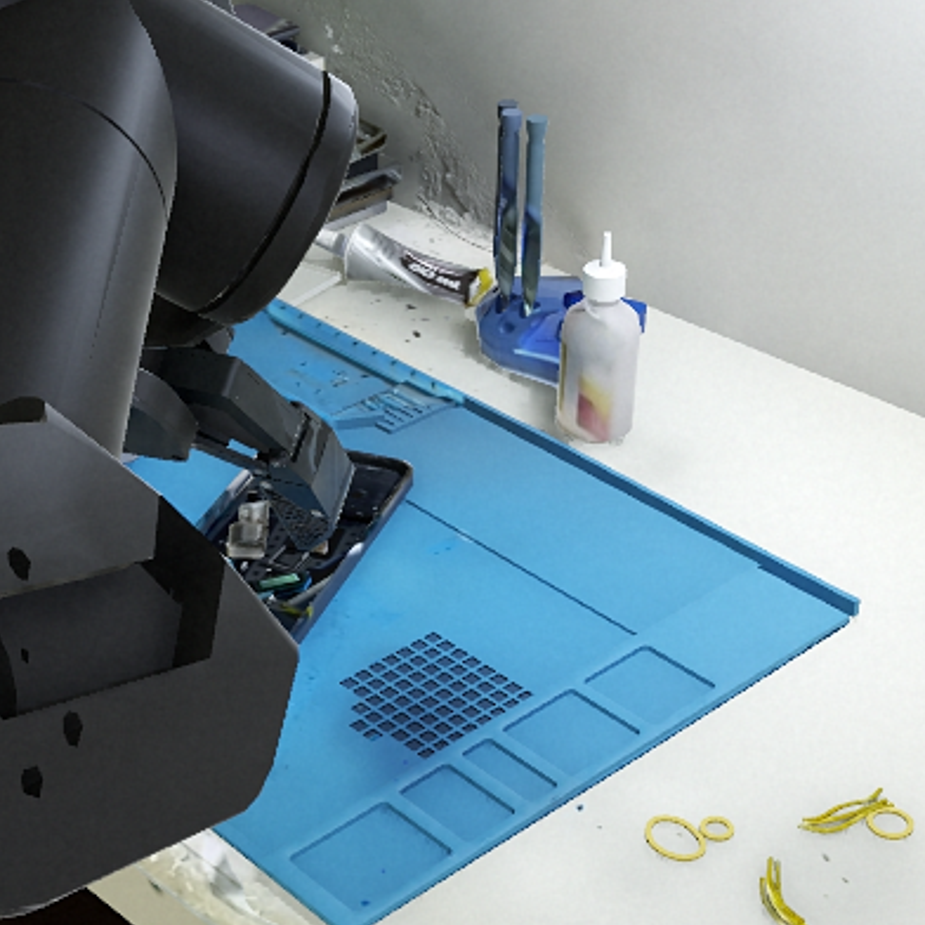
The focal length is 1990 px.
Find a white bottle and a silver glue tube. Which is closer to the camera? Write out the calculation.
White bottle: at (591, 399), depth ≈ 96.2 cm
Silver glue tube: at (454, 284), depth ≈ 111.7 cm
Comparison: 96.2 < 111.7
Closer: white bottle
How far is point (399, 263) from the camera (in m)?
1.112
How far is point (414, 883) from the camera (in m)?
0.718
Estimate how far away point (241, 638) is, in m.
0.372
